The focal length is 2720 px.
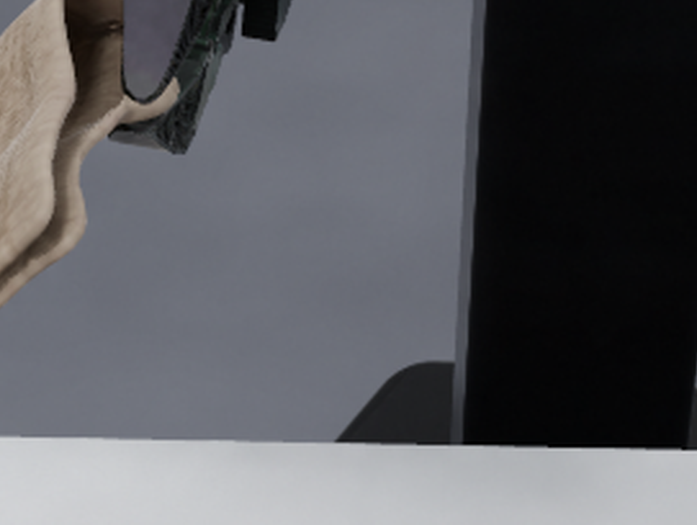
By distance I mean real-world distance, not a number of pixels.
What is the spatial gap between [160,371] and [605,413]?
0.909 meters

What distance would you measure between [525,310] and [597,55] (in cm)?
18.9

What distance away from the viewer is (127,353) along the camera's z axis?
2653mm

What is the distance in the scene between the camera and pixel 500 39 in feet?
5.382

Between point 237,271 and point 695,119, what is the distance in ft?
3.795

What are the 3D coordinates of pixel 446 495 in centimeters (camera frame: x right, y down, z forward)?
(4.4, 10.6, 124.7)

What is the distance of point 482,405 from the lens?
1.790 m

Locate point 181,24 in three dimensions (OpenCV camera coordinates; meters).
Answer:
(-0.053, -0.075, 0.858)

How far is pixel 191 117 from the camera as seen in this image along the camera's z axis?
2.963 ft

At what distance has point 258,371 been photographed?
8.640 ft

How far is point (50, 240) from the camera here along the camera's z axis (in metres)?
0.782

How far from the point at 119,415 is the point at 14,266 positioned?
5.885 feet

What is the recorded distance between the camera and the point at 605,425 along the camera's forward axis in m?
1.797

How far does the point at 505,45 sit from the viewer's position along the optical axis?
1641 millimetres

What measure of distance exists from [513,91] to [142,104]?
827mm

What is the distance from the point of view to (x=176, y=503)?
4.060 ft

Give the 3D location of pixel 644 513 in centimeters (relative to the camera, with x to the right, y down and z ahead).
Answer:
(13.3, 11.3, 124.0)
